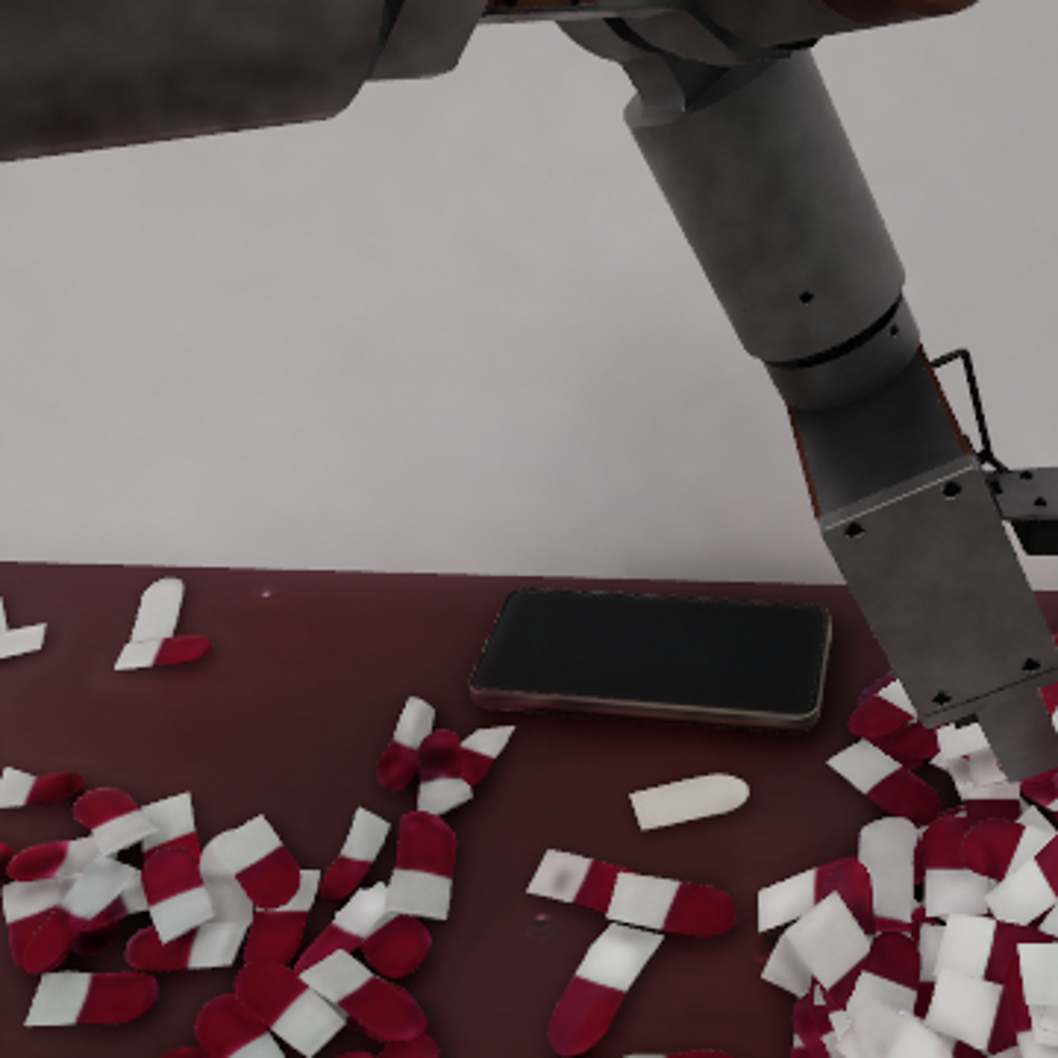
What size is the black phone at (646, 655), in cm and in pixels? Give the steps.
True size: about 16.9 cm
Opposite edges: (485, 643), (825, 670)
Size in the image = sqrt((825 - 485)^2 + (670 - 643)^2) = 341 px
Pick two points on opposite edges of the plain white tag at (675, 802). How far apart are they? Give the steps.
True size: about 5.0 cm
Opposite edges: (634, 812), (746, 787)
Size in the image = sqrt((746 - 634)^2 + (812 - 787)^2) = 115 px
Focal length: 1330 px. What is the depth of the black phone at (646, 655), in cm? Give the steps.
Depth = focal length * true size / size in the image = 1330 * 16.9 / 341 = 65.9 cm
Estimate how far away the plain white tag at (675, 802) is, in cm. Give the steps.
Depth = focal length * true size / size in the image = 1330 * 5.0 / 115 = 57.8 cm
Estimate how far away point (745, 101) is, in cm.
33.6
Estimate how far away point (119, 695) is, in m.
0.696
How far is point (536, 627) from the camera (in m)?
0.674
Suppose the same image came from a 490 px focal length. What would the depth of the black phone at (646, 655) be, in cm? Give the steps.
Depth = focal length * true size / size in the image = 490 * 16.9 / 341 = 24.3 cm
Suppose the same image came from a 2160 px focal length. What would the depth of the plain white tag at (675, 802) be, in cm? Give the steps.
Depth = focal length * true size / size in the image = 2160 * 5.0 / 115 = 93.9 cm
